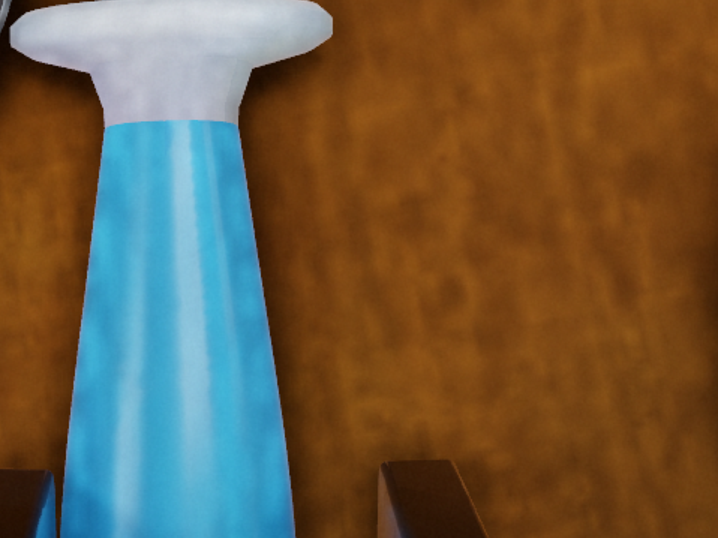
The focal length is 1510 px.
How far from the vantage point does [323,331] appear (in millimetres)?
161

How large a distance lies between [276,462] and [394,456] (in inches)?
0.70

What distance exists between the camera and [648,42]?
16.6 centimetres

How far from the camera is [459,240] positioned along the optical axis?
0.536 feet

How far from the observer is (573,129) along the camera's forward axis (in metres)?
0.165

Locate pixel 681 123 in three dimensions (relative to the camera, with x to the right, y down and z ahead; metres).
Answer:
(0.034, -0.016, 0.166)

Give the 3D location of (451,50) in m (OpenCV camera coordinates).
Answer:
(0.010, -0.024, 0.165)

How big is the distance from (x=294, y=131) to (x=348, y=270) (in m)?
0.016

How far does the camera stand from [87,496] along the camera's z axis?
14.6 centimetres

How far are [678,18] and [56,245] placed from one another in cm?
7.1

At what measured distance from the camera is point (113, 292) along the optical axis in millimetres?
147

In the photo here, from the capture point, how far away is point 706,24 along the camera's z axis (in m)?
0.167

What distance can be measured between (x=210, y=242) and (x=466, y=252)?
3.0cm

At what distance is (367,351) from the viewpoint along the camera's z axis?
16.2 centimetres

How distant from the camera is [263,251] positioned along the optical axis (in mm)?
161

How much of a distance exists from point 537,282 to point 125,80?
49 mm

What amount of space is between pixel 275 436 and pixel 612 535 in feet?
0.129

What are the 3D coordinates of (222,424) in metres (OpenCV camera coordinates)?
(-0.013, 0.015, 0.146)
